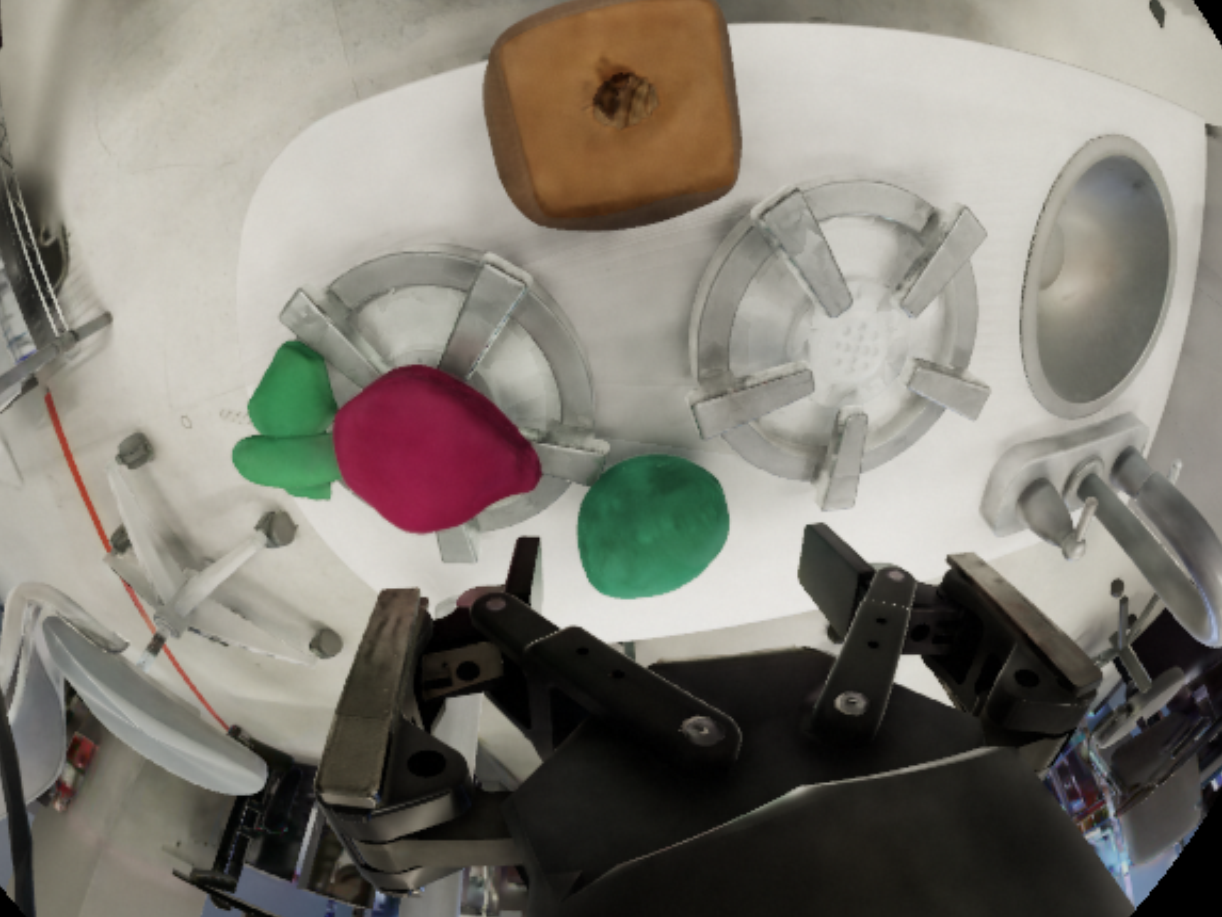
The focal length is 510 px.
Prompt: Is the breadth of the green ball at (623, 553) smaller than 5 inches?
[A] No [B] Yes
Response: [B] Yes

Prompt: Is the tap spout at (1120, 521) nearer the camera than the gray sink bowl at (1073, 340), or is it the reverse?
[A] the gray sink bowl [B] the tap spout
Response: [B] the tap spout

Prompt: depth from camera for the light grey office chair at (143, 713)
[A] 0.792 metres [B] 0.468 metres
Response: [B] 0.468 metres

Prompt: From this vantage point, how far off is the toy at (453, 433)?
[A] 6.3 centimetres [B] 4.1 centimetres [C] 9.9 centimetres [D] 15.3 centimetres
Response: [D] 15.3 centimetres

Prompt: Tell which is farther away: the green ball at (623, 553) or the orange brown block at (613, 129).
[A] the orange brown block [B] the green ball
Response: [B] the green ball

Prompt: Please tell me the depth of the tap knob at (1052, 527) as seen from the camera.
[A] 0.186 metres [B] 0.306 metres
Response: [A] 0.186 metres

